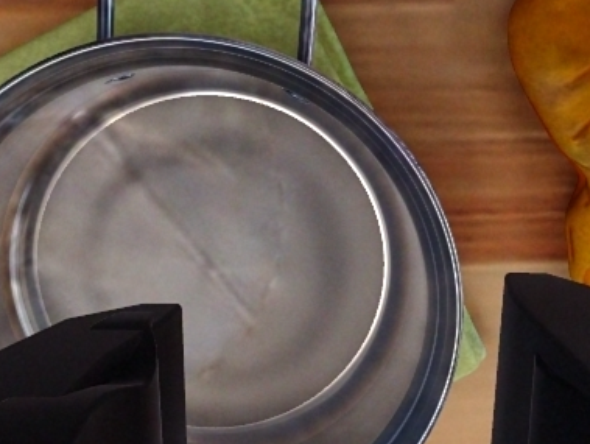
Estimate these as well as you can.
**Question:** Can you tell how far the silver metal container @ column 310, row 440 is from the camera? (in cm) Tell me briefly.
**Answer:** Roughly 14 cm.

**Question:** Can you tell how far the point at column 368, row 31 is from the camera? (in cm) Tell me briefly.
**Answer:** Roughly 13 cm.

**Question:** Can you tell how far the point at column 383, row 27 is from the camera? (in cm) Tell me briefly.
**Answer:** Roughly 13 cm.

**Question:** Can you tell how far the point at column 425, row 184 is from the camera? (in cm) Tell me briefly.
**Answer:** Roughly 10 cm.

**Question:** Can you tell how far the point at column 3, row 150 is from the camera? (in cm) Tell me briefly.
**Answer:** Roughly 11 cm.

**Question:** Can you tell how far the point at column 324, row 404 is from the camera? (in cm) Tell me briefly.
**Answer:** Roughly 15 cm.

